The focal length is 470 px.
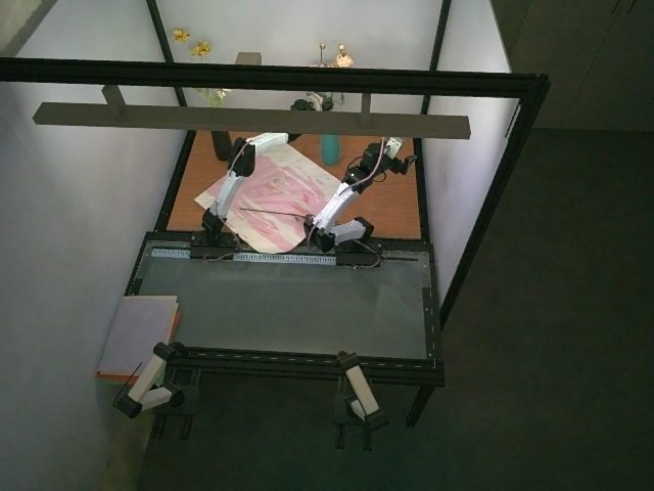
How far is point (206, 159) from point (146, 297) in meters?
0.79

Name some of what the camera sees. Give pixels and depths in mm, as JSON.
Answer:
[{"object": "teal vase", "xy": [330, 155], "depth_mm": 2221}]

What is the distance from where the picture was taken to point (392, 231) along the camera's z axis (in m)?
2.04

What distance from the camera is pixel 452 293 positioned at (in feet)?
5.83

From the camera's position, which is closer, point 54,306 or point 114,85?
point 114,85

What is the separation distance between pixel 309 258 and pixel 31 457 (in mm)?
1130

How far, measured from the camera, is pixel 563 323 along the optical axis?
2.61 m

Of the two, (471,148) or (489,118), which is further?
(471,148)

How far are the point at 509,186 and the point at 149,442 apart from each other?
2668 millimetres

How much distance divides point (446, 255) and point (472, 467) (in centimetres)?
108.9

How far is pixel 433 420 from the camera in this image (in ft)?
7.58

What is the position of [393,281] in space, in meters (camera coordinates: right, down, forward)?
(0.269, 0.146, 1.895)

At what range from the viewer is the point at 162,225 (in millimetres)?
2084

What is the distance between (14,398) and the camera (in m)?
1.26

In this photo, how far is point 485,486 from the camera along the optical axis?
214.0 centimetres

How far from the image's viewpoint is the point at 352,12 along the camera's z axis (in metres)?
1.97

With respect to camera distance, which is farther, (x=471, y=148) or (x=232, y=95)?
(x=232, y=95)

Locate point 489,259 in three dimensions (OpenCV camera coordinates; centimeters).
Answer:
(99.3, 8.4, 286.6)
